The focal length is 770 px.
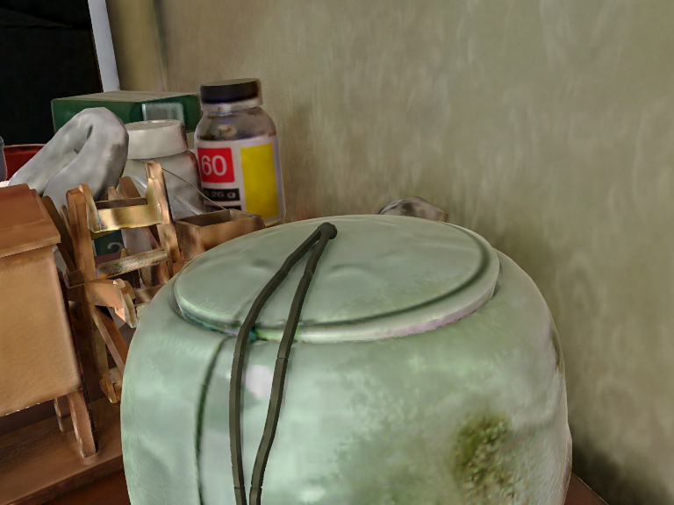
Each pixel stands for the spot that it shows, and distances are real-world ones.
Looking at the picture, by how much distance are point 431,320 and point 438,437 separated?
0.03 meters

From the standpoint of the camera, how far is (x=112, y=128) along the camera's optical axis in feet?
1.15

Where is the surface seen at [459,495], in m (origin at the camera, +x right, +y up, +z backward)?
(0.029, -0.057, -0.181)

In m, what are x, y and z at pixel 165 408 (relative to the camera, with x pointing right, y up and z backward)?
(-0.043, -0.039, -0.191)

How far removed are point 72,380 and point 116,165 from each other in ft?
0.37

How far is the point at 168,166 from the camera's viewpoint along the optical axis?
0.48 metres

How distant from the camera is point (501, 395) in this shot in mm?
185

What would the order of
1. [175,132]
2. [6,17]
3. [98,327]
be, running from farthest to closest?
[6,17] > [175,132] > [98,327]

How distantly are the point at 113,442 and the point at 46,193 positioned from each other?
128mm

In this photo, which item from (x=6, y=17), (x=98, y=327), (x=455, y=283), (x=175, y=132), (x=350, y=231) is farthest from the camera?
(x=6, y=17)

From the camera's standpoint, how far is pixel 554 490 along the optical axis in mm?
207

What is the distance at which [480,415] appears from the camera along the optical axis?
18.1 centimetres

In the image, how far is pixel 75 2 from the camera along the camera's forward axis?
1299mm

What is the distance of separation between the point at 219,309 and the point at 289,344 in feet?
0.09

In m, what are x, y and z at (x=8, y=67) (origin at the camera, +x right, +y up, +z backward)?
(-0.555, 0.312, -1.295)

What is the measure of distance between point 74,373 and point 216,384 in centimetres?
12.5

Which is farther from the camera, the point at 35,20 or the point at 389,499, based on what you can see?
the point at 35,20

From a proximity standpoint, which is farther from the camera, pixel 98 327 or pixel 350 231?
pixel 98 327

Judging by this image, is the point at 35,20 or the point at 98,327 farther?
the point at 35,20

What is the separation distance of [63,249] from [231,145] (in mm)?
202

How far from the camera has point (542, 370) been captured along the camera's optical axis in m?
0.20

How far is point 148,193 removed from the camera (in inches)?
11.97

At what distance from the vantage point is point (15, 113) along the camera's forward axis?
131.7 cm
